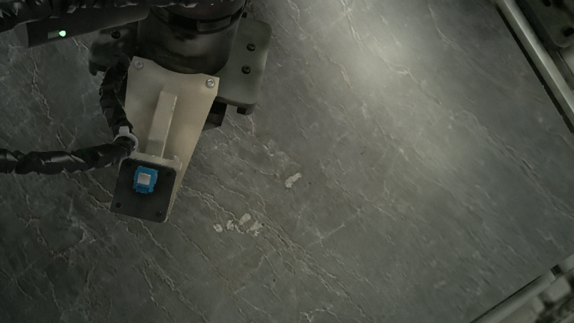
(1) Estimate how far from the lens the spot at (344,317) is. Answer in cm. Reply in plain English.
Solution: It's 52.7cm away.
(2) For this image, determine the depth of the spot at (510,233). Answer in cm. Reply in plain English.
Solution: 56.1cm.
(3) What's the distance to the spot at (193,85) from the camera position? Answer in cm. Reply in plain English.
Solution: That's 40.0cm.
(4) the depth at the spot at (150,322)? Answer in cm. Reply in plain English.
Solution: Maybe 50.3cm.
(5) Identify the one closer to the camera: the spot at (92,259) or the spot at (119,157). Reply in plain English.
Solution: I'd say the spot at (119,157).
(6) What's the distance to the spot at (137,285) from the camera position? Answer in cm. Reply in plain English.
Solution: Close to 50.5cm.
